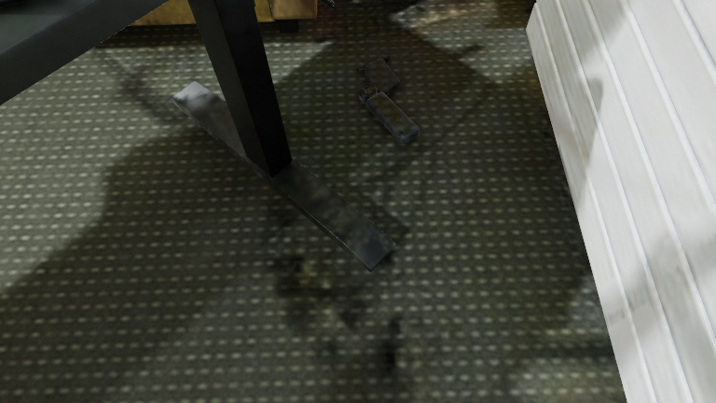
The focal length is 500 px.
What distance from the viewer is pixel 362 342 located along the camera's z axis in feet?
3.00

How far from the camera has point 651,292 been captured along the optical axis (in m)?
0.63

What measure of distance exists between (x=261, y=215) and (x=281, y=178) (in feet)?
0.33

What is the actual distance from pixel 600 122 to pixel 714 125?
9.48 inches

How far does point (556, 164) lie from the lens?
1.09 m

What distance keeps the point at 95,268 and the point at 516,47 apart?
42.98 inches

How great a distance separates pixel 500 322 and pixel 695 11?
0.59 meters

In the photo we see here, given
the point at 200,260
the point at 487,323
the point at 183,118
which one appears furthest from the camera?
the point at 183,118

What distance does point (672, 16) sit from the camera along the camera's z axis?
566 mm

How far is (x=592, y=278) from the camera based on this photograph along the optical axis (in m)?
0.96

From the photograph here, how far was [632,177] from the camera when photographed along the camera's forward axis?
0.66 m

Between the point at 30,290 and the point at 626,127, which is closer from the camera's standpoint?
the point at 626,127

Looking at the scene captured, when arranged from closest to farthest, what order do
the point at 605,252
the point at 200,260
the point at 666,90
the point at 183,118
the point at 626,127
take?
the point at 666,90 → the point at 626,127 → the point at 605,252 → the point at 200,260 → the point at 183,118

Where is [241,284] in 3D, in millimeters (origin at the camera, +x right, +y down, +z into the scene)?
(-225, 160, 977)

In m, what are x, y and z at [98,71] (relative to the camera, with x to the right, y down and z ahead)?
(-0.652, -0.327, 1.268)

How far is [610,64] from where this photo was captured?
713 millimetres

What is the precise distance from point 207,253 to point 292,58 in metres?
0.55

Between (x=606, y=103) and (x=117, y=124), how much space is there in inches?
40.49

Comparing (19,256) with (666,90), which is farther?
(19,256)

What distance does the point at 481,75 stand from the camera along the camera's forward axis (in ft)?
4.03

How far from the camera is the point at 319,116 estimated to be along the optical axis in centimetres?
117.8

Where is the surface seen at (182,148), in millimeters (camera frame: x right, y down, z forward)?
(-397, -119, 1141)

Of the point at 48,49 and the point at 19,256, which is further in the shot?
the point at 19,256
